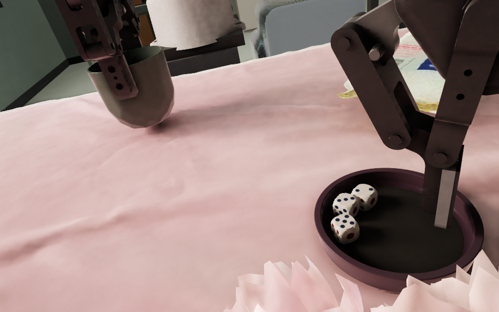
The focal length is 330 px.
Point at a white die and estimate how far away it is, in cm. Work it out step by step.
Pixel: (344, 224)
Endpoints: (339, 215), (351, 242)
Size in pixels = sqrt((351 - 339)**2 + (242 - 215)**2) = 30 px
True size ~ 1.6 cm
Distance = focal length * true size / size in pixels = 330 * 1.6 / 30 = 17.6 cm
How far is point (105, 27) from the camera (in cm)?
25.0
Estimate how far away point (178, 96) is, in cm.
42.5
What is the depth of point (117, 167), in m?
0.30
